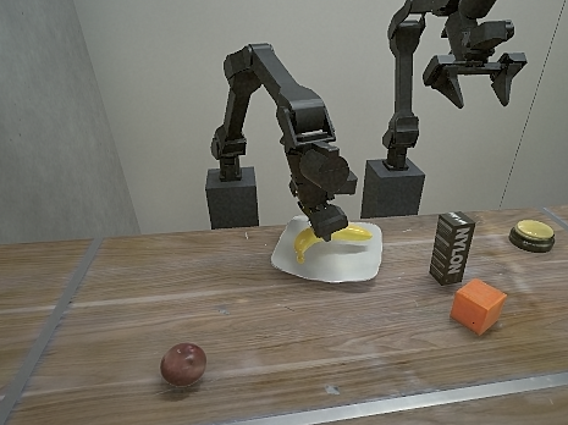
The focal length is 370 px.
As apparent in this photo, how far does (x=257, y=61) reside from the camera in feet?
2.279

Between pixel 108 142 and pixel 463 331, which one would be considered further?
pixel 108 142

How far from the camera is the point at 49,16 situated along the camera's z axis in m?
1.202

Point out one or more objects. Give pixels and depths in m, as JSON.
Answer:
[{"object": "black box", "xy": [455, 254], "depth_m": 0.622}, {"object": "orange block", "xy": [483, 299], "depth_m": 0.543}, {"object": "push button", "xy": [520, 235], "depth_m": 0.745}]

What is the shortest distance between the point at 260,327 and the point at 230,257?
0.208 metres

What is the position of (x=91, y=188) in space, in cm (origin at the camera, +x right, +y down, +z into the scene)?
(-67.2, -7.9, 134.5)

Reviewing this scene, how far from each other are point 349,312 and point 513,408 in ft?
0.851

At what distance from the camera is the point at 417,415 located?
0.440m

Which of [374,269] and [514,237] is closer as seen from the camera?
[374,269]

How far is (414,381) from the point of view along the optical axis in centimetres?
48.3

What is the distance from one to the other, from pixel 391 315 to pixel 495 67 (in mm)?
527

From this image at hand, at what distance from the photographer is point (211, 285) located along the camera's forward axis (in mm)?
677

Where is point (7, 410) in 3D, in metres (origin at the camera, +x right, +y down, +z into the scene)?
(-0.352, 0.255, 0.472)

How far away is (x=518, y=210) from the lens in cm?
88.9

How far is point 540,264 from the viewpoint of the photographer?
27.59 inches

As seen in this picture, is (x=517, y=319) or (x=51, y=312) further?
(x=51, y=312)

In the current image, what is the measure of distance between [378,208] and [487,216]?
0.331 meters

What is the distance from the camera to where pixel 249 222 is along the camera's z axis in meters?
1.106
